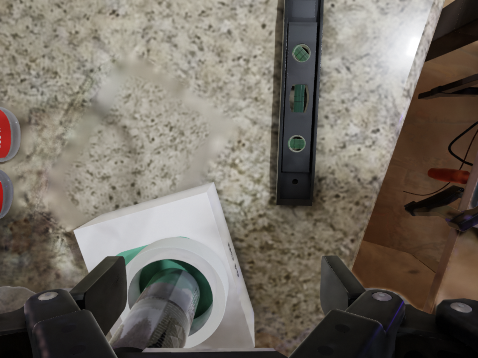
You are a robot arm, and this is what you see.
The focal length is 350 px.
required end effector move to reach the cylindrical container at column 151, row 314 (millimeters; count right and down and forward as positive): -56, 70, 91
vertical aim offset for the black spirit level at column 301, row 20, gripper frame (millimeters; positive means down): -175
offset from gripper axis to the point at column 201, row 302 (millimeters; positive means right and down): -30, 104
